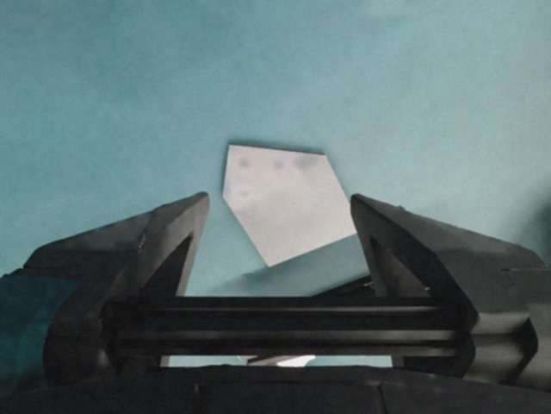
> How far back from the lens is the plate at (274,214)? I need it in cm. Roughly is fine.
23
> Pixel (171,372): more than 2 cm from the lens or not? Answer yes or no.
yes
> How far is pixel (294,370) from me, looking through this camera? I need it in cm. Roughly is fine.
6
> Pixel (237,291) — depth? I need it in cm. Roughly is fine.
28
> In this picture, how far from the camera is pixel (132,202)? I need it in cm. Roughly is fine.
23
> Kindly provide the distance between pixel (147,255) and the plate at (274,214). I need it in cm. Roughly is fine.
14
